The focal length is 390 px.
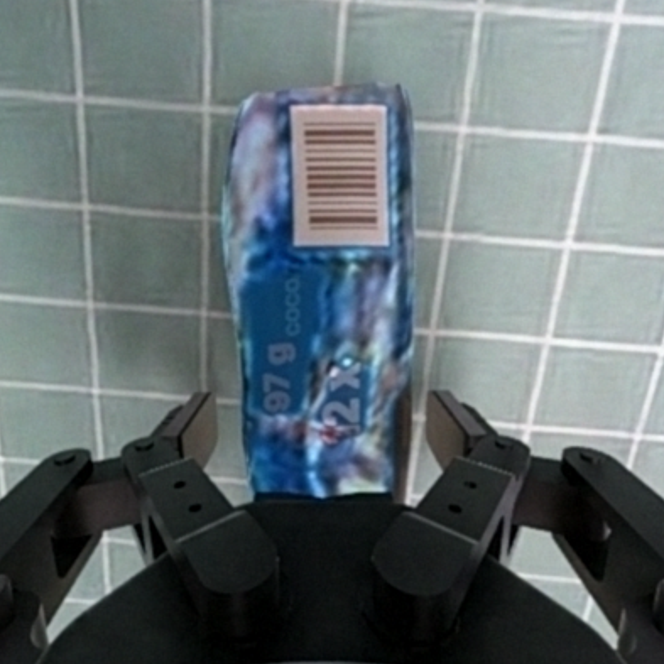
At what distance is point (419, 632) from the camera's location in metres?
0.055

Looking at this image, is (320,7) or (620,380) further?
(620,380)

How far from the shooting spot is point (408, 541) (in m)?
0.063

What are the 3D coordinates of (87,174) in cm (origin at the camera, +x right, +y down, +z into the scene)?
(-9.7, -6.1, 14.3)

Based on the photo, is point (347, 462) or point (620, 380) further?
point (620, 380)

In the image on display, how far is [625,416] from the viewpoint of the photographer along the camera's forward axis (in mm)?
179

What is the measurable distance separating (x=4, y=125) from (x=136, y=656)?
0.179 metres

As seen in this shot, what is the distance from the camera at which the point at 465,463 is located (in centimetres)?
8.9

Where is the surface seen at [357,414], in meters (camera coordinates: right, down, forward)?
(0.006, 0.026, 0.125)

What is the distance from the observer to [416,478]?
18.1 centimetres

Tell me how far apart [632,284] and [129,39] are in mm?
213

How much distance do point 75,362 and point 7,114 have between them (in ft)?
0.325

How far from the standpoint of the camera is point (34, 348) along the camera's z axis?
158 millimetres

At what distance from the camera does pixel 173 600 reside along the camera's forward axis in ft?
0.198

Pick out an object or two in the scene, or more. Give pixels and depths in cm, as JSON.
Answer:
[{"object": "blue food package", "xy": [320, 250], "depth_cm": 11.2}]

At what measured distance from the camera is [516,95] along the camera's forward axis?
0.478 feet

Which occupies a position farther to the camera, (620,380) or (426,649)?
(620,380)

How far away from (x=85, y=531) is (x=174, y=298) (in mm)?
89
